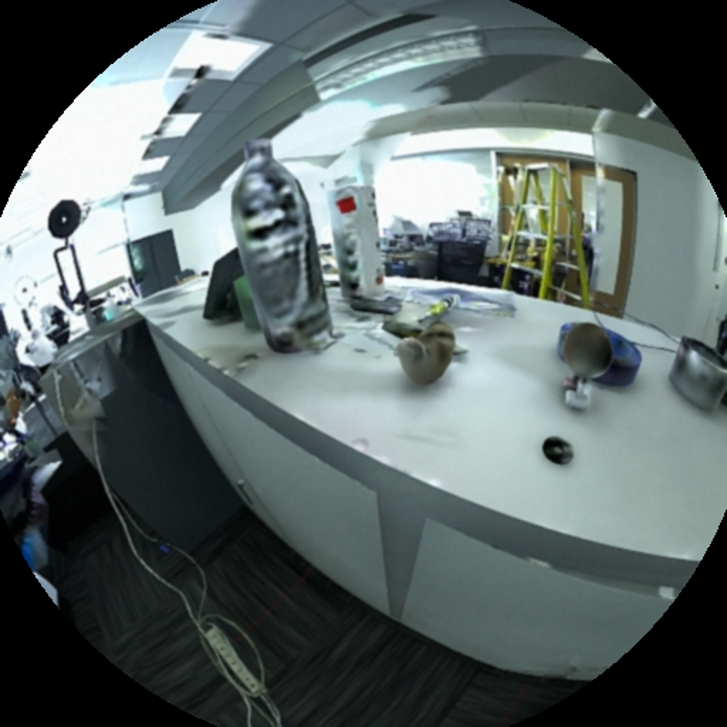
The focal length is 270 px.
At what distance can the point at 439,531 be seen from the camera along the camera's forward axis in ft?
0.553

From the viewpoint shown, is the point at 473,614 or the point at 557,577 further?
the point at 473,614

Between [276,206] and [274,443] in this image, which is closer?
[276,206]

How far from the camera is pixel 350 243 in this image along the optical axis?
433 millimetres

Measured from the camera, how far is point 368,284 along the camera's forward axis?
47.2cm

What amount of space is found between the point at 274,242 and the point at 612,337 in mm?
411

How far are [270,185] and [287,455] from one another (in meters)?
0.285

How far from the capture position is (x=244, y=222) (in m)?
0.231

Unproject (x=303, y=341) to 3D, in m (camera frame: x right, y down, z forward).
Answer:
(-0.070, -0.026, 0.309)

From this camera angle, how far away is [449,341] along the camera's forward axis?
22.7 centimetres

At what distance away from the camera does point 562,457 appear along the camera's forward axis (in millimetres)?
141

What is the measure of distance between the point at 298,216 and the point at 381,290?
10.45 inches

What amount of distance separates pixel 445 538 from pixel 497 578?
65 millimetres

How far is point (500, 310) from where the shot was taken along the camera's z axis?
1.240ft

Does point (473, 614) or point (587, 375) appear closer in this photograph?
point (587, 375)

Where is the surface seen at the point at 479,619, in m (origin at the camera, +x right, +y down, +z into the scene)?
(0.157, 0.347, 0.222)

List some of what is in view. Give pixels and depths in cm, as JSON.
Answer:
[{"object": "dark grey angular plate", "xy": [382, 307], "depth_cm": 41.7}, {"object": "bottle", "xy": [276, 280], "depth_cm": 26.6}, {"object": "plastic bag", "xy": [507, 300], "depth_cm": 42.3}]

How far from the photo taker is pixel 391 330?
1.117 feet
